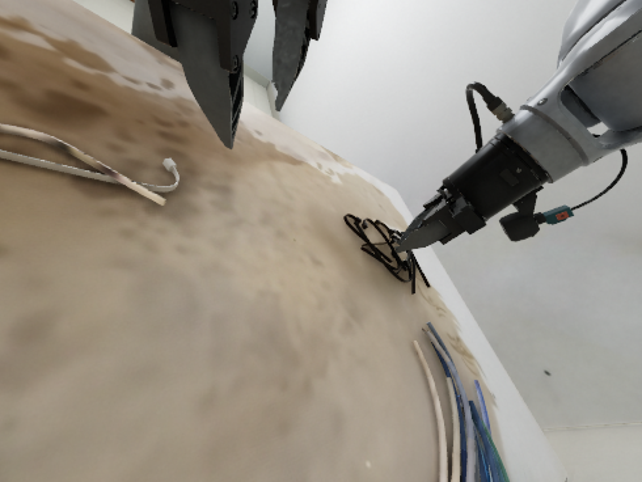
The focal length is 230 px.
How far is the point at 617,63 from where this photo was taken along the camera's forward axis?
0.170 metres

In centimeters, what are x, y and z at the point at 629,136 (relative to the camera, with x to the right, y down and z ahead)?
(25.4, -8.7, 18.8)

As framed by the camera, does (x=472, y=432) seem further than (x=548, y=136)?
Yes

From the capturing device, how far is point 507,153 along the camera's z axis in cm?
21.7

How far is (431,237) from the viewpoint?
271 mm

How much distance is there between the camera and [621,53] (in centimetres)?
16.6

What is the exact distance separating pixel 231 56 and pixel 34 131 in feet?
0.528

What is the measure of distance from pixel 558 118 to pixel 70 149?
1.225 feet

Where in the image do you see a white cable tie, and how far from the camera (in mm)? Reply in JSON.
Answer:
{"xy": [12, 156], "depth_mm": 135}

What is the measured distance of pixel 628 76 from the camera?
0.560ft

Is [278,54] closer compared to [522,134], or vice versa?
[278,54]

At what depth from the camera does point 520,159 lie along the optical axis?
212 millimetres

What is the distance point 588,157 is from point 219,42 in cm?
28.9

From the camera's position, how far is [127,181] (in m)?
0.161

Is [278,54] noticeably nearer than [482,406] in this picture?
Yes

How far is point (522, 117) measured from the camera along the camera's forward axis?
21.2cm

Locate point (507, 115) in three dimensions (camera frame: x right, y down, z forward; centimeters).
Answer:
(18.4, -12.4, 22.4)

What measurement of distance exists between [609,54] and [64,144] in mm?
398
